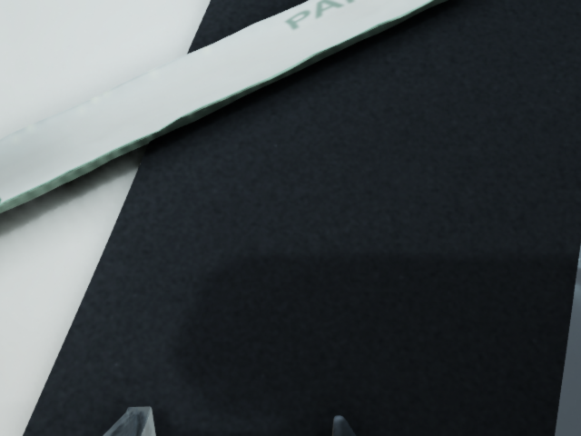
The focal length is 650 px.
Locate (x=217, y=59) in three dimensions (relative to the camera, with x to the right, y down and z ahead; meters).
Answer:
(-0.014, -0.030, 0.124)

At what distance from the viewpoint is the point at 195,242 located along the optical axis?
12.2cm

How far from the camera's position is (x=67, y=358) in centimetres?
11.6

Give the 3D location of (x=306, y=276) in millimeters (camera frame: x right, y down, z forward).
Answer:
(3, 11, 119)

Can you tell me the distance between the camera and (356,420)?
110 millimetres

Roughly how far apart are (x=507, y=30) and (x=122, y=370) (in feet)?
0.332

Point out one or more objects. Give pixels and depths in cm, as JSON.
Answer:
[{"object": "wrapped straw", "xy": [172, 97], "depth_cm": 12.2}]

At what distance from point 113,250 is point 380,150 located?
0.054 m

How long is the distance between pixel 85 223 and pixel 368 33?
6.7cm

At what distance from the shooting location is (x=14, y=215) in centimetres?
12.9

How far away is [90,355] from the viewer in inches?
4.56

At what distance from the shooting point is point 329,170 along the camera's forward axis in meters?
0.126

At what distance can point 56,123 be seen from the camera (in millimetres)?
119

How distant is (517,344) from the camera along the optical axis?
11.3 cm

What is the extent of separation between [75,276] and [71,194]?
0.017 meters

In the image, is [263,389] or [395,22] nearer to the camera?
[263,389]

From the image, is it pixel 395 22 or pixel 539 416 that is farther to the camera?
pixel 395 22
